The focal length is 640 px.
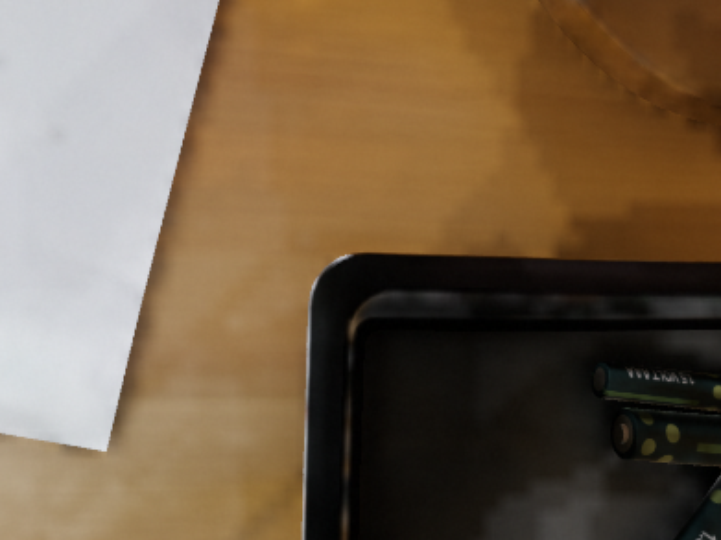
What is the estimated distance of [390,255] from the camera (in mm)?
125

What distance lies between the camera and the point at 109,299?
0.606 feet

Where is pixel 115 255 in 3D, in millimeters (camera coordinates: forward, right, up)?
(185, -70, 4)

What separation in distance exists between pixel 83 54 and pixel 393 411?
13.2cm

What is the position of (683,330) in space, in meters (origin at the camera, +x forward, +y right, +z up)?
(0.182, 0.093, -0.018)

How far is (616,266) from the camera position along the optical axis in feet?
0.43

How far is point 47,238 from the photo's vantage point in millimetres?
183

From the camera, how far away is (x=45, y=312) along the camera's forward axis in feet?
0.60

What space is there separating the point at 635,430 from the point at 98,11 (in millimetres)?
187

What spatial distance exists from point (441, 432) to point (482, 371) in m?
0.02

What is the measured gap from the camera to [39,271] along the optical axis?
0.598 feet

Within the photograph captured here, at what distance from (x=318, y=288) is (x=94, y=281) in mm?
91

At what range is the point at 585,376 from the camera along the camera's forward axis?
0.585 feet

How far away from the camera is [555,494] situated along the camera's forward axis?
17.8 centimetres

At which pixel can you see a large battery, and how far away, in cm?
[709,448], 16.8 cm
